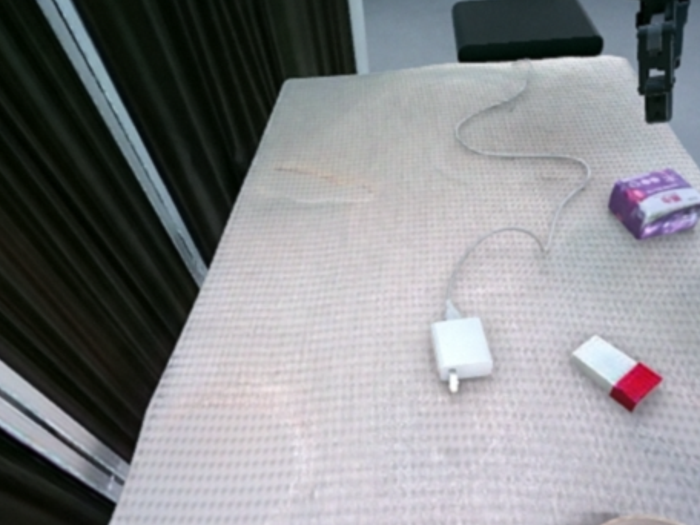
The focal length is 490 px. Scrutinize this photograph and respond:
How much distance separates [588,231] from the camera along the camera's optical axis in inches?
22.68

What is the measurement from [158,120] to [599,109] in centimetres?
86.7

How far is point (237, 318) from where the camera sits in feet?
1.82

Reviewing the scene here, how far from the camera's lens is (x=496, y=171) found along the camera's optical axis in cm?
67.4

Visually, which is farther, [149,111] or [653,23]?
[149,111]

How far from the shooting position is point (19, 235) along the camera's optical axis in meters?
0.66

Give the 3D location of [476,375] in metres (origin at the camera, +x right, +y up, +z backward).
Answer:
(0.122, -0.108, -0.463)

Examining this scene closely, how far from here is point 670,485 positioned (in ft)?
1.24

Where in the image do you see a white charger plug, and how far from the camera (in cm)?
(473, 359), 44.7 cm

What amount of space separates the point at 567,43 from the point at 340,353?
1394 mm

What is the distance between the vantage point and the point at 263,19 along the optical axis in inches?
44.04

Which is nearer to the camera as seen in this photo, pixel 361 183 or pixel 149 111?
pixel 361 183

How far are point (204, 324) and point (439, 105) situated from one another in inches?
20.50

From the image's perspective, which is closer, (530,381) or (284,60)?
(530,381)

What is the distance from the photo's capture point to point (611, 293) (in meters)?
0.51

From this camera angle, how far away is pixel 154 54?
1.01 metres

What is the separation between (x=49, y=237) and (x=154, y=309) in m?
0.34

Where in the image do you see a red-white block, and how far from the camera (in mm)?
(588, 359), 446 mm

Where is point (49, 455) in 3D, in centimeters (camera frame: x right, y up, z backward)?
(-38.3, -24.7, -63.6)
